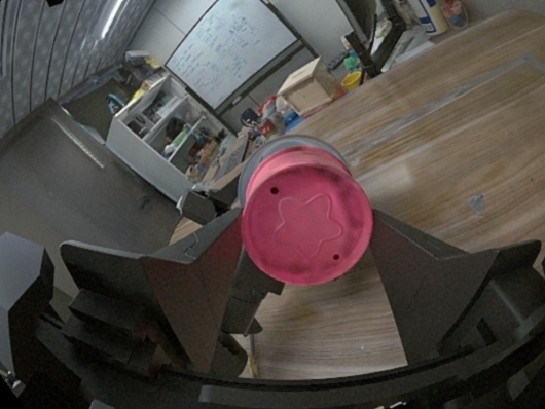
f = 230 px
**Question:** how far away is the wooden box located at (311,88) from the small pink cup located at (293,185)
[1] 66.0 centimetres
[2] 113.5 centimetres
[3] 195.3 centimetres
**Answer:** 1

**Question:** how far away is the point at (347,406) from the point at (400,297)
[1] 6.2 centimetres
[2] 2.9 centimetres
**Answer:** 1

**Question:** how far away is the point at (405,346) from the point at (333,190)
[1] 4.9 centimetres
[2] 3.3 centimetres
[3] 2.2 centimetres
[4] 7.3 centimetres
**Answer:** 4

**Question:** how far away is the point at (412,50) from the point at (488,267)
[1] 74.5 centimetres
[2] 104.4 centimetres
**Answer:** 1

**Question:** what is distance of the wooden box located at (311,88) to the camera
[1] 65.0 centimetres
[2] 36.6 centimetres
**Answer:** 1

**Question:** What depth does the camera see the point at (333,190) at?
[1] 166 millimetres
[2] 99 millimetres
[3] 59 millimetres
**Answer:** 2

